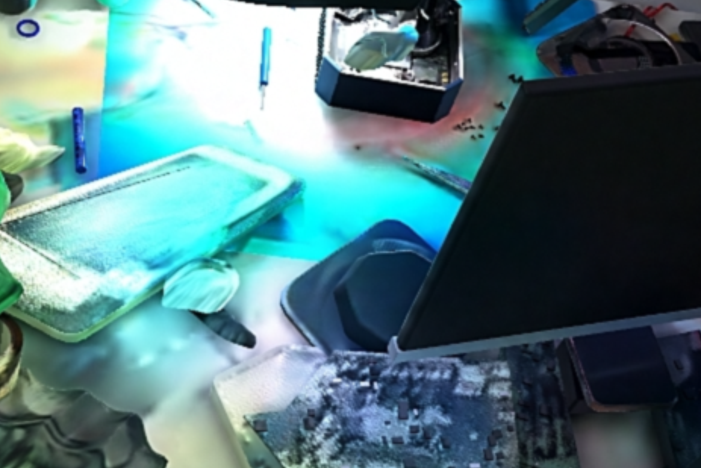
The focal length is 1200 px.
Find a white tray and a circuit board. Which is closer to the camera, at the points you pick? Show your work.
White tray: at (185, 206), depth ≈ 98.7 cm
Circuit board: at (373, 447), depth ≈ 87.2 cm
Comparison: 87.2 < 98.7
Answer: circuit board
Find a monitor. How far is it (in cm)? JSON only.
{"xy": [663, 193], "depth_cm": 72.0}
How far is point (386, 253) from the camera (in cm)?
97.4
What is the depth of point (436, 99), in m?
1.061
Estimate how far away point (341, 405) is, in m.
0.888
